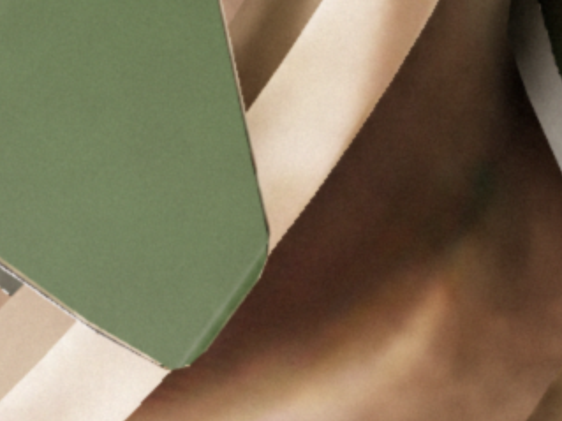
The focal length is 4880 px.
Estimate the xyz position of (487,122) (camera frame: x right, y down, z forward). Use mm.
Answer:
(17, -7, 393)

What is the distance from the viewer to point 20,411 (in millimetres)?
364

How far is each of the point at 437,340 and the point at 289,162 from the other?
0.033 meters

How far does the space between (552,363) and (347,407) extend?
21 mm

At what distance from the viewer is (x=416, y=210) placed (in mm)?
387

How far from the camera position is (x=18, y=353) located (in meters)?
0.368

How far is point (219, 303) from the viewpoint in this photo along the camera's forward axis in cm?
35.3

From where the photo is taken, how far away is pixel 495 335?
0.395 meters

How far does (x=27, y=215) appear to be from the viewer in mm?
350

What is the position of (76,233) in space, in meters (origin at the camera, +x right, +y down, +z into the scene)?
(-0.015, 0.002, 0.350)

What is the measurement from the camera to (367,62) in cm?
36.6

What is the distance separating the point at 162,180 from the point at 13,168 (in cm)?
1.1

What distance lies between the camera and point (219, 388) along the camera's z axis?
1.254ft

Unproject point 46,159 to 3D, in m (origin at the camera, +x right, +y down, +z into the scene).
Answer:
(-0.017, -0.004, 0.350)

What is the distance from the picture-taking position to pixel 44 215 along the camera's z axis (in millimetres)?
350
